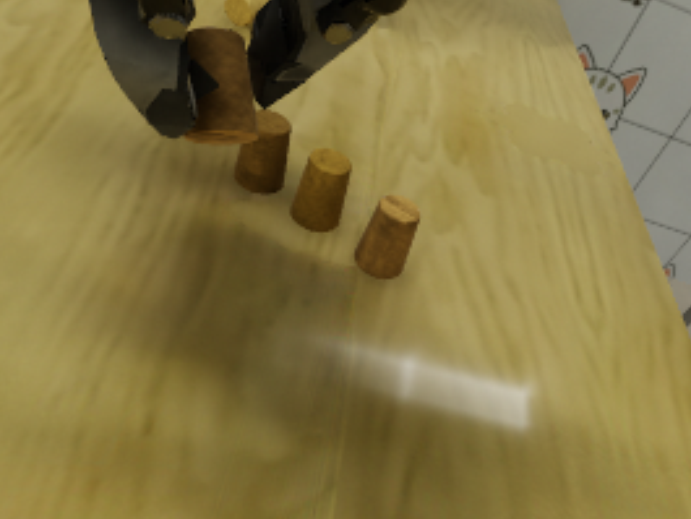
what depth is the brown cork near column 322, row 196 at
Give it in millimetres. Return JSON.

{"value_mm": 257}

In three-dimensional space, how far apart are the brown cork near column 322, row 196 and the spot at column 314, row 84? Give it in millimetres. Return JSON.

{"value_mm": 131}

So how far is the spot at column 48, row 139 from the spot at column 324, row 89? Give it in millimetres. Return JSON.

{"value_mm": 154}

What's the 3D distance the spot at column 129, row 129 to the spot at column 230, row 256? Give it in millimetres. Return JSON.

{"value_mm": 86}

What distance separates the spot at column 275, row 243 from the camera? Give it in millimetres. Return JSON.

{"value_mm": 258}

